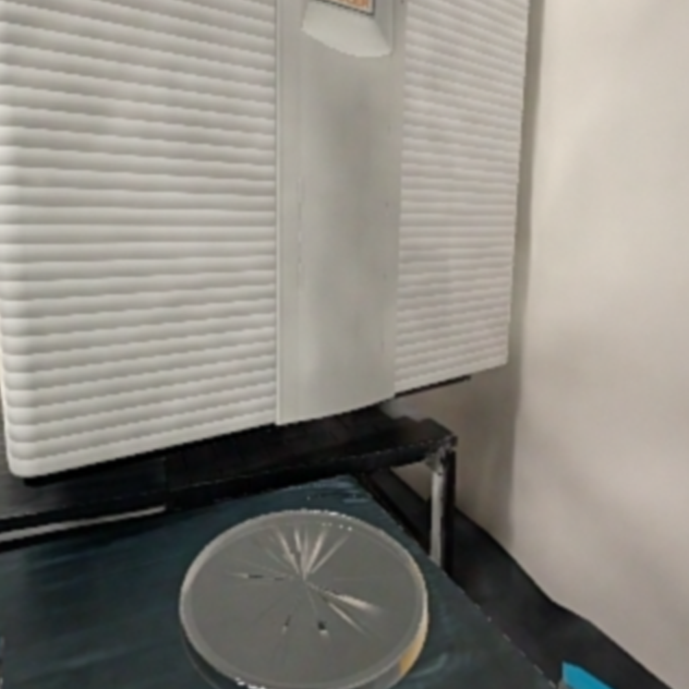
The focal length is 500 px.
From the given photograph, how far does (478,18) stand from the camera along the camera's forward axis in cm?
30.7

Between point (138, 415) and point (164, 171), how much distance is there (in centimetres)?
11.3

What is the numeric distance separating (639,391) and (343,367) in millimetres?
188

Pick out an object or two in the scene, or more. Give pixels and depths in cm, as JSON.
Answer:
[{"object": "petri dish", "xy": [330, 598], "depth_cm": 20.5}]

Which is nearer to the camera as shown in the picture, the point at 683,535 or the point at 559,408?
the point at 683,535

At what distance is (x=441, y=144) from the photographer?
30.9 cm

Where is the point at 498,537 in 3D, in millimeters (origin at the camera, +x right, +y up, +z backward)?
(132, -163, -472)

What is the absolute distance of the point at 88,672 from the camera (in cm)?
17.7

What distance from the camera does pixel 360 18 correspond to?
10.05 inches

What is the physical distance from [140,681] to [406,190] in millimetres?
262

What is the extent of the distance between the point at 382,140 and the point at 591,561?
322mm

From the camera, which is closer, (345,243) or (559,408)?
(345,243)

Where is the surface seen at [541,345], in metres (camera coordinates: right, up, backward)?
(0.149, 0.004, -0.396)

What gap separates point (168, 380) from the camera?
9.26 inches

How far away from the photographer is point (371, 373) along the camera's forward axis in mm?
307

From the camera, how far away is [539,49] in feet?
1.17

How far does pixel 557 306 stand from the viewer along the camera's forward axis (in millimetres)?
377

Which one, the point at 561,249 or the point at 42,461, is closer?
the point at 42,461
